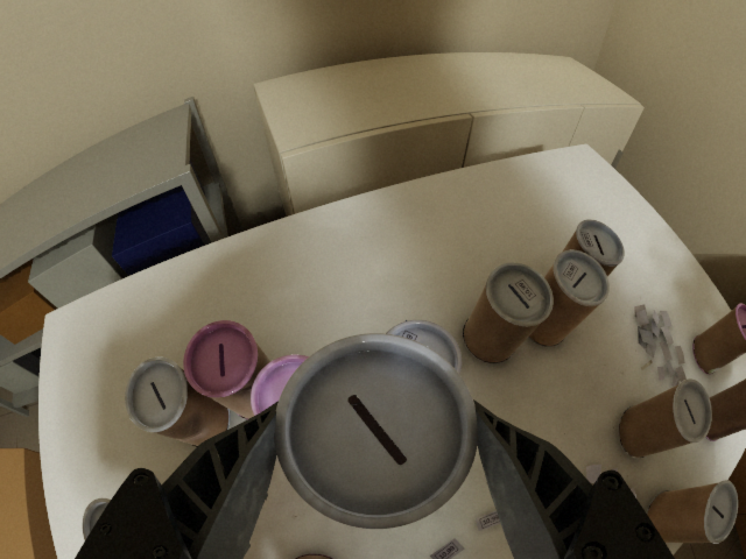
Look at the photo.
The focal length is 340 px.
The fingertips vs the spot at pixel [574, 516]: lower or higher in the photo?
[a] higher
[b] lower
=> a
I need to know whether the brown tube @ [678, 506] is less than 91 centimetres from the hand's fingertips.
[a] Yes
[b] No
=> a
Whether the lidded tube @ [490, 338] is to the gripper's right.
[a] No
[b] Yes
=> b
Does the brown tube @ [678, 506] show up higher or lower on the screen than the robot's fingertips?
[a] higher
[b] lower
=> b
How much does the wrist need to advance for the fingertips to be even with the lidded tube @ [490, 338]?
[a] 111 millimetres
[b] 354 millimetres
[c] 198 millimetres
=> c
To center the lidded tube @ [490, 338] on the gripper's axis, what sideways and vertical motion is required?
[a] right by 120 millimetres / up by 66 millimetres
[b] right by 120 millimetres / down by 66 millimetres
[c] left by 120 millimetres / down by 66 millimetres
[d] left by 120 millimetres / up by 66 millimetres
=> b
